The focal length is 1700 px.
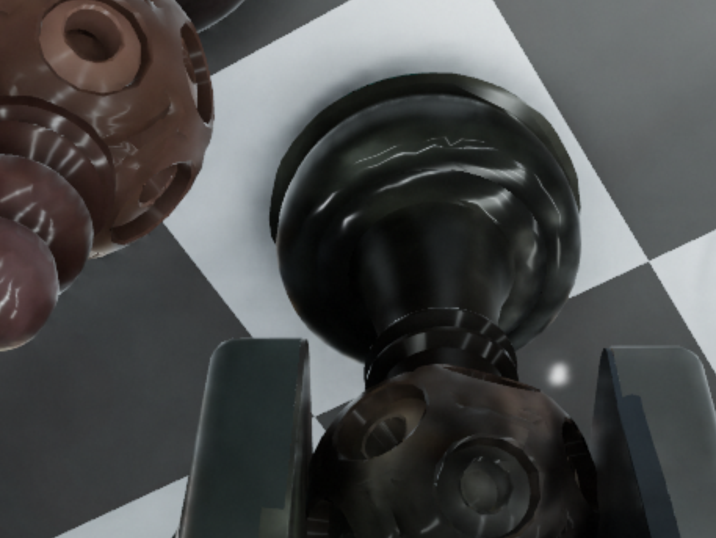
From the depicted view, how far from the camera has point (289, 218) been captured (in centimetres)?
14.8

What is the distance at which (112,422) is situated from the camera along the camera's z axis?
181mm

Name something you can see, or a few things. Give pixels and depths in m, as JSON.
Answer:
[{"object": "dark brown pawn", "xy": [25, 121], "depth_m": 0.099}]

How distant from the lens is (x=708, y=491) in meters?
0.107

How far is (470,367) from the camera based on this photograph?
0.129 metres

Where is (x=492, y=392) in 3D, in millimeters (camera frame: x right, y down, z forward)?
(9, 9, 117)

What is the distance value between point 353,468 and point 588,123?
5.7 centimetres

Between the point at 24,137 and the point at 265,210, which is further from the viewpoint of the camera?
the point at 265,210

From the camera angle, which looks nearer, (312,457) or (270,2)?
(312,457)

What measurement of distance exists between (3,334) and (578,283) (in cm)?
8.9

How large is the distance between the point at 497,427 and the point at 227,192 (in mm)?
58

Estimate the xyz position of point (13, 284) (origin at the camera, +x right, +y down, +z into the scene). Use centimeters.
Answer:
(-1.8, 0.1, 9.0)

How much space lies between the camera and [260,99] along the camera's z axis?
0.522 ft

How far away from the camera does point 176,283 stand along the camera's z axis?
171 millimetres

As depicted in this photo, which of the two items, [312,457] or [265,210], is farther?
[265,210]

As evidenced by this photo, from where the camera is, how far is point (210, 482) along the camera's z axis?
10.7 centimetres

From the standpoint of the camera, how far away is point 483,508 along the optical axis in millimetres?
116
